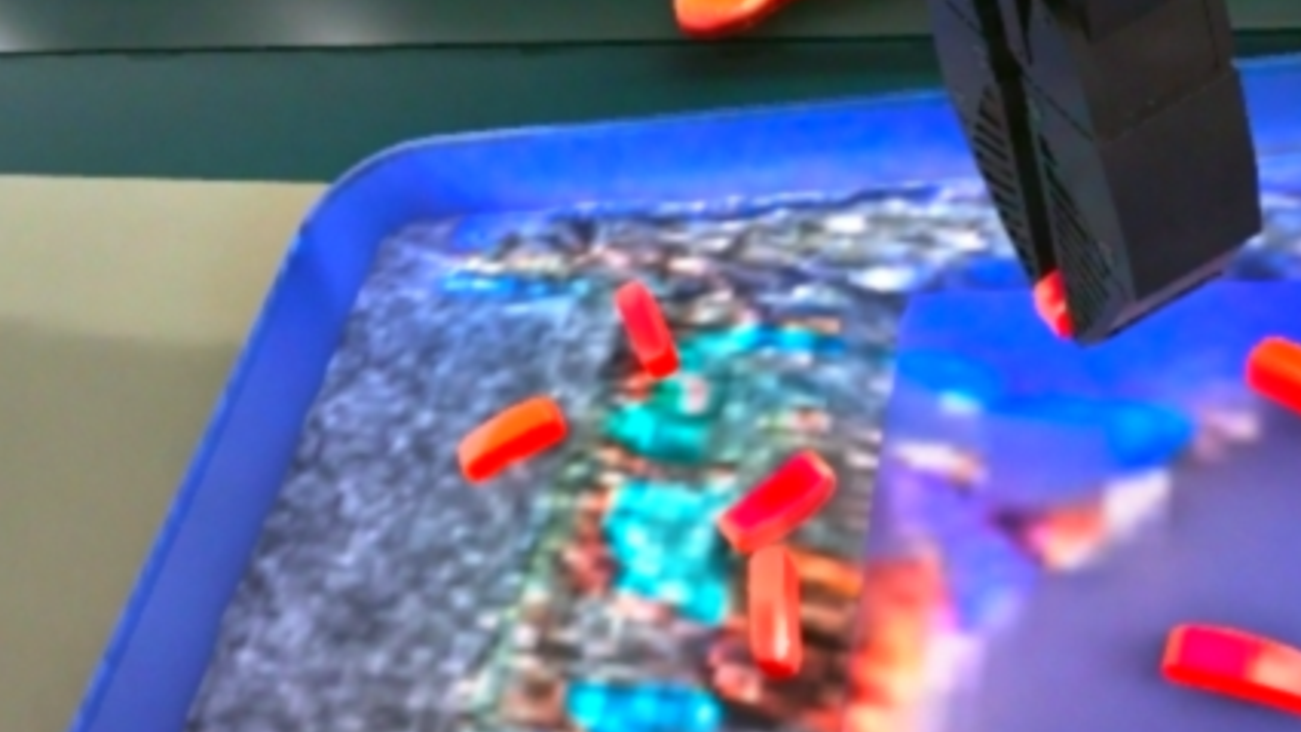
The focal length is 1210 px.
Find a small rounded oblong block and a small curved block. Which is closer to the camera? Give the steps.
Small rounded oblong block: at (785, 583), depth ≈ 30.6 cm
Small curved block: at (1238, 656), depth ≈ 26.4 cm
Depths: 26.4 < 30.6
Closer: small curved block
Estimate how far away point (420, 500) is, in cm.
37.6
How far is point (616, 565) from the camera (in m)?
0.343
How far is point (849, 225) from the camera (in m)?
0.377
